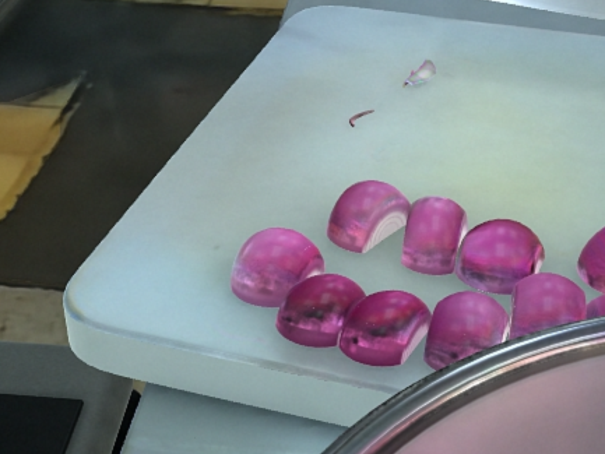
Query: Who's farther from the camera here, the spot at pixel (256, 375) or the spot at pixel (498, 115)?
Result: The spot at pixel (498, 115) sits farther back.
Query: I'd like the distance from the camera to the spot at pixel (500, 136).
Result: Looks like 71.1 centimetres.
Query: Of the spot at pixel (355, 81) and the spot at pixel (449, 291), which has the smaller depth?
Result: The closer one is the spot at pixel (449, 291).
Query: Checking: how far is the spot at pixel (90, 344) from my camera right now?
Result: Estimated at 56.7 centimetres.
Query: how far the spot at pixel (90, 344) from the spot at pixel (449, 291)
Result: It comes to 17.4 centimetres.
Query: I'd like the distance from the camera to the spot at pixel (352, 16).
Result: Depth: 85.9 centimetres.
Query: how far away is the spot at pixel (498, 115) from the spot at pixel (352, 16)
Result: I get 17.2 centimetres.
